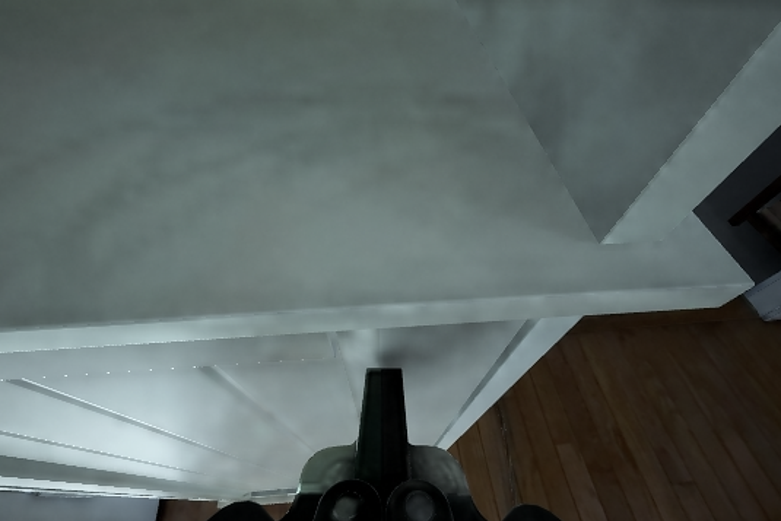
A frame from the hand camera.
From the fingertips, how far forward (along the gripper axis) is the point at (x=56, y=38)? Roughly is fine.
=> I'd say 5 cm.
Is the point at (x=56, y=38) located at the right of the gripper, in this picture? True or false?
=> false
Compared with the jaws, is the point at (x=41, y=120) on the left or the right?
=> Pretty sure it's left.
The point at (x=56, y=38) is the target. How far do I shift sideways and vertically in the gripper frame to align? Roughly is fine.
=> It's 12 cm to the left and 11 cm up.
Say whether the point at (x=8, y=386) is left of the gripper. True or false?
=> true
